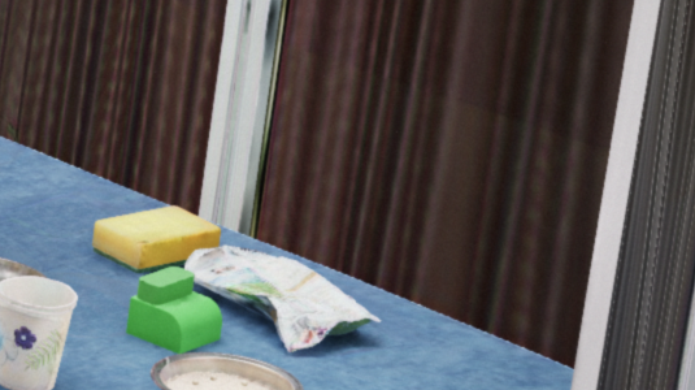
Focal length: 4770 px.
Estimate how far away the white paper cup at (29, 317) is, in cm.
439.7
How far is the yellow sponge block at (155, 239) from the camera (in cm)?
458.4
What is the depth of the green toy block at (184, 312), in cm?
450.8
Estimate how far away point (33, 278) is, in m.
4.223
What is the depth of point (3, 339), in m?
4.184
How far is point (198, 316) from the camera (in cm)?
434.7
